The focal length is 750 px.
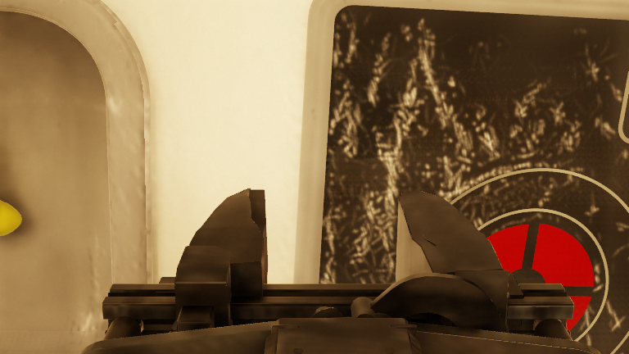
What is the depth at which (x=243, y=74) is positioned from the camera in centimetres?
24.0

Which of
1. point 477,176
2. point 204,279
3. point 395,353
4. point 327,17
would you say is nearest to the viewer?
point 395,353

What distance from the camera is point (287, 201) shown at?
25.6cm

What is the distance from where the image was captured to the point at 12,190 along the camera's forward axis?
0.320 metres

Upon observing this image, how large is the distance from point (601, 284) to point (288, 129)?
0.126 m

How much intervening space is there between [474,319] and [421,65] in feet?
0.360

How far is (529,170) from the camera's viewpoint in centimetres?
25.3

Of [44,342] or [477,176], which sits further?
[44,342]

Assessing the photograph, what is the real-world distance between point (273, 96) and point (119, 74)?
49 millimetres

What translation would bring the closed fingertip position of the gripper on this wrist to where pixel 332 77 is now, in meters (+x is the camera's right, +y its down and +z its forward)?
(0.001, -0.047, 0.033)

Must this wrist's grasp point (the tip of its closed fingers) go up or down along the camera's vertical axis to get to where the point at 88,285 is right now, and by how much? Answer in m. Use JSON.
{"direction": "down", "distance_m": 0.033}

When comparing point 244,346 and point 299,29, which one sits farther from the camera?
point 299,29

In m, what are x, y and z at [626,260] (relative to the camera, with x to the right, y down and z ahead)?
(0.111, 0.030, 0.267)

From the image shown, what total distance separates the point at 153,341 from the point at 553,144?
0.526ft

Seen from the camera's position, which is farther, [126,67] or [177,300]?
[126,67]

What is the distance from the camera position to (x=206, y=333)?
0.464 feet

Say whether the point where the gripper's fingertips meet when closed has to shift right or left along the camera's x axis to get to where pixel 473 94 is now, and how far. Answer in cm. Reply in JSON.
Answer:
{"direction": "right", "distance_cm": 4.7}

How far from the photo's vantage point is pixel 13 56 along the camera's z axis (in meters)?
0.302

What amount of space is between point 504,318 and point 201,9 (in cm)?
13.4

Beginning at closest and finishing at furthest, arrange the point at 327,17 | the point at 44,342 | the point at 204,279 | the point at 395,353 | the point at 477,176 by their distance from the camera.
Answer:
the point at 395,353 → the point at 204,279 → the point at 327,17 → the point at 477,176 → the point at 44,342

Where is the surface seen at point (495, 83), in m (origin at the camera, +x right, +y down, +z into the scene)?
(0.058, -0.030, 0.242)

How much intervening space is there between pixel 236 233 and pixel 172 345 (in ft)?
0.119

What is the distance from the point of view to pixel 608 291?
270 millimetres

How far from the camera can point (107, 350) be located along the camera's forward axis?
0.141 m

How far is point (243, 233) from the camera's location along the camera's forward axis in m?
0.170

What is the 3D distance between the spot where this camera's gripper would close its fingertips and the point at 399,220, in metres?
0.021

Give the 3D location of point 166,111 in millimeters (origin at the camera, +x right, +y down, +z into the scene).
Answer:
(-48, -21, 243)
